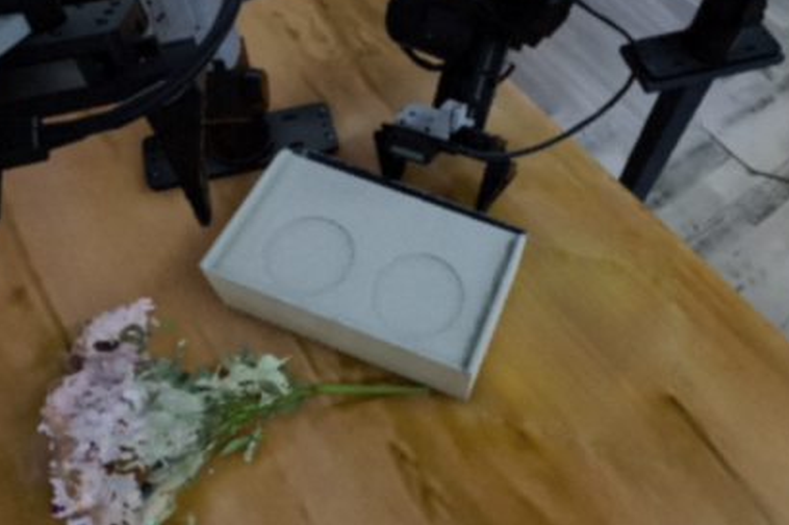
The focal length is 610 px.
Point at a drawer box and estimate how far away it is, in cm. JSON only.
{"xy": [372, 281], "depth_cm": 51.8}
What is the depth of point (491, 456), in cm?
52.0
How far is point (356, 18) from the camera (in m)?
0.79
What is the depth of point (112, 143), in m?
0.66
